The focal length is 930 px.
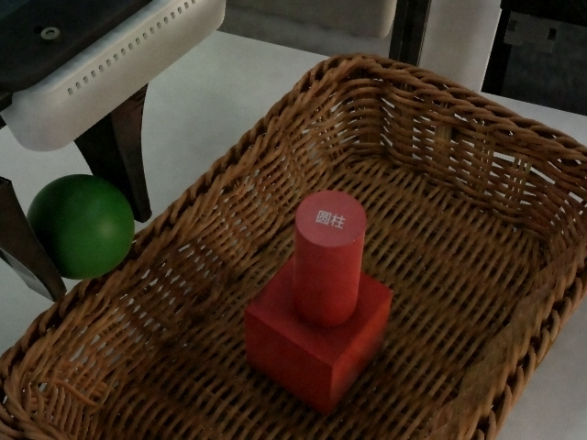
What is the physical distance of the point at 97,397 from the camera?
0.437m

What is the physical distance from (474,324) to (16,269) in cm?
22.8

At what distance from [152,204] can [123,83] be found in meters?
0.255

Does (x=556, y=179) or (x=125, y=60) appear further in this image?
(x=556, y=179)

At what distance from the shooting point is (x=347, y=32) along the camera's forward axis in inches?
40.45

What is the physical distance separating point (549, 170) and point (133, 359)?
0.777 feet

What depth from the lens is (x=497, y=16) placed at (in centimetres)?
105.2

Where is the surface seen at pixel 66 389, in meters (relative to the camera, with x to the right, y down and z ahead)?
(-0.103, 0.076, 0.420)

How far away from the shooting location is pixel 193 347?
0.479 meters

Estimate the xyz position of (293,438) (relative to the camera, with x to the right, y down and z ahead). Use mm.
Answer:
(0, 102, 432)

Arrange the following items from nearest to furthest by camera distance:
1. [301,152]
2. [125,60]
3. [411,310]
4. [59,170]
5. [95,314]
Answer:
[125,60] → [95,314] → [411,310] → [301,152] → [59,170]

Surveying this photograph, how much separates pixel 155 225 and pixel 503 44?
1.108 m

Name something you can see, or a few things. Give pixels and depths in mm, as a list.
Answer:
- brown wicker basket (529, 311): 438 mm
- red cylinder (316, 225): 366 mm
- red cube (349, 344): 403 mm

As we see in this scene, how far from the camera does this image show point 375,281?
0.422 metres

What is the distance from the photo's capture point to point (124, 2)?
10.80 inches

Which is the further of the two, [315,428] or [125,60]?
[315,428]

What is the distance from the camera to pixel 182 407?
0.439 m

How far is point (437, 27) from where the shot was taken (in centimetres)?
103.7
